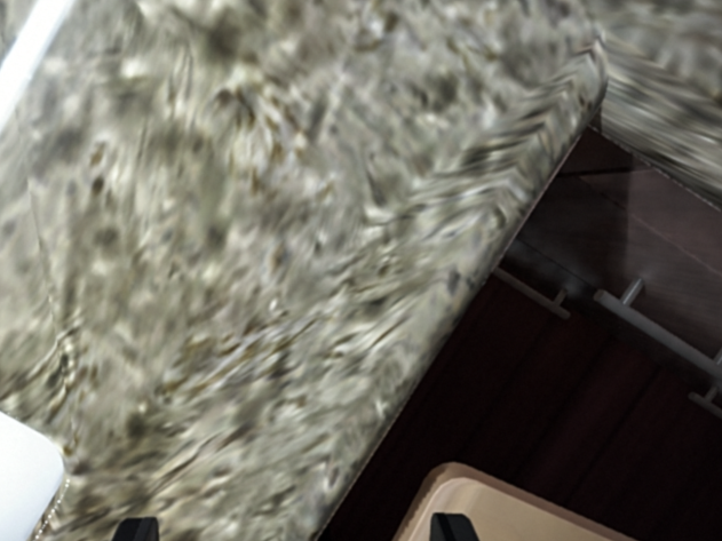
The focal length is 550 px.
What's the distance from my viewpoint to the surface at column 538, row 138?
Answer:
0.199 metres.
Can you estimate how far the surface at column 283, row 323 is from the surface at column 465, row 458?
Answer:
1.058 metres.
What is the distance between the surface at column 537, row 169 and the surface at column 338, row 26, measured point to point?
Answer:
0.084 metres.
Note to self: check how much farther the surface at column 465, row 458 is from the camera than the surface at column 338, row 26.
Answer:
0.976 metres.
From this vantage point, how far off is the surface at column 533, row 388?
Answer:
1.163 metres.
